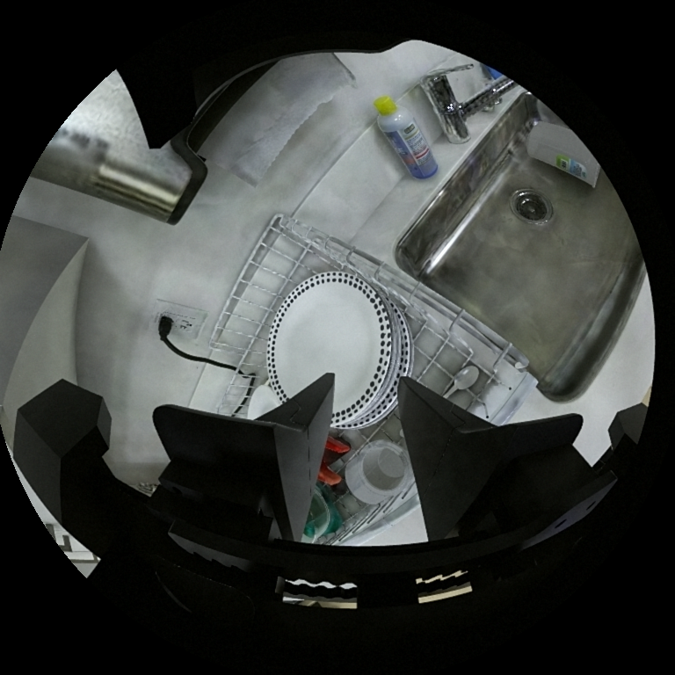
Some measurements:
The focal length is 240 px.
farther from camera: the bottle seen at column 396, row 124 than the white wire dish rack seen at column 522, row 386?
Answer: yes
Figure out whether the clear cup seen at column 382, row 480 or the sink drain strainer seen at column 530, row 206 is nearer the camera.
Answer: clear cup
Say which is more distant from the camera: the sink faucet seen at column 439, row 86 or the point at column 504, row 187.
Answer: point at column 504, row 187
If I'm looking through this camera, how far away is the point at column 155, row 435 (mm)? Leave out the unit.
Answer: 550
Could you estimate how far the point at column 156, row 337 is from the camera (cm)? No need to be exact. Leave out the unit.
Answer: 39
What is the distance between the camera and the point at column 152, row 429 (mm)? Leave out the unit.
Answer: 529
